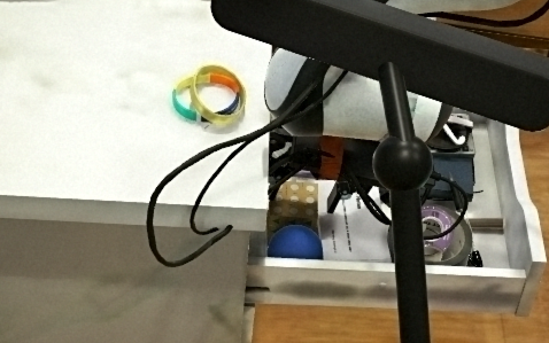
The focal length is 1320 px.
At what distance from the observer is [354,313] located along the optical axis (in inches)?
83.93

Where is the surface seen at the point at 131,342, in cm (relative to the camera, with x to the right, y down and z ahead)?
(-16.5, 19.8, 153.5)

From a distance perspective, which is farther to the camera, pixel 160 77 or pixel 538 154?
pixel 538 154

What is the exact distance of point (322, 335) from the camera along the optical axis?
2.098m

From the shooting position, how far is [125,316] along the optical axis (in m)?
1.499

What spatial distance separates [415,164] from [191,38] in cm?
87.1

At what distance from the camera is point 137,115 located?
4.415 feet

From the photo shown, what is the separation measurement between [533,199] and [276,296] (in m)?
0.948

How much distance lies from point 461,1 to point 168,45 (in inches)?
16.53

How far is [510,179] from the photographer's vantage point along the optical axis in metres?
1.581

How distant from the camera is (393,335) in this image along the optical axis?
210.7cm

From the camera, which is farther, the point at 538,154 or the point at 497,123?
the point at 538,154

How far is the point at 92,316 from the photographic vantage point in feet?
4.916

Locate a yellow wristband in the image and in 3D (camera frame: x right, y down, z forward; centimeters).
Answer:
[193,95], at (-8.2, -7.7, 133.7)

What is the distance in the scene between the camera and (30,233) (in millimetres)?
1395

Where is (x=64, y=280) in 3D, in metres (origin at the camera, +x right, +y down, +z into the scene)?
(-0.229, 0.119, 1.452)

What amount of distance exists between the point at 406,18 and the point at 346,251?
901mm

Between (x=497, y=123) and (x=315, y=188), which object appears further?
(x=497, y=123)
